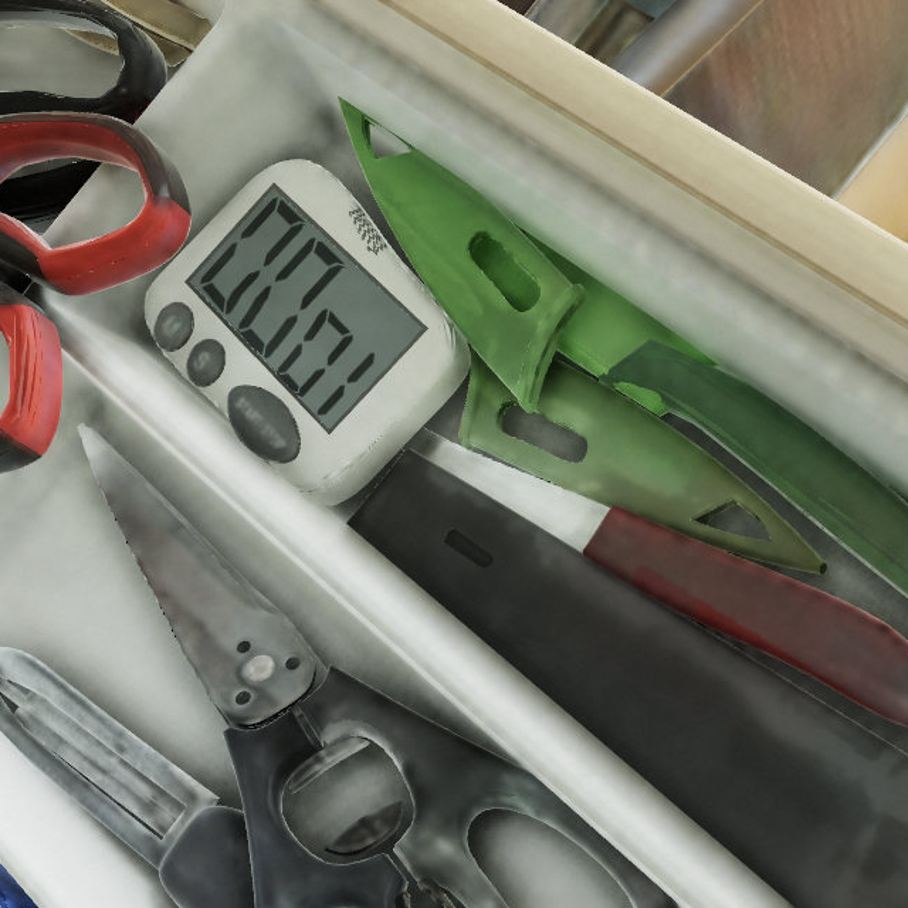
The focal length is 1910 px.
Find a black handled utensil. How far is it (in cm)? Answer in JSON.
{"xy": [202, 878], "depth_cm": 41.8}
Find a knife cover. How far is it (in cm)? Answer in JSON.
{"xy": [656, 468], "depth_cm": 42.0}
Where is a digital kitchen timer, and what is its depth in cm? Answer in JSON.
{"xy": [234, 321], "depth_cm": 47.0}
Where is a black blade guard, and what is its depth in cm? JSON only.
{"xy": [517, 592], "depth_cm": 42.3}
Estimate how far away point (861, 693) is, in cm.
38.1
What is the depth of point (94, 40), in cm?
53.1
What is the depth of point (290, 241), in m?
0.472
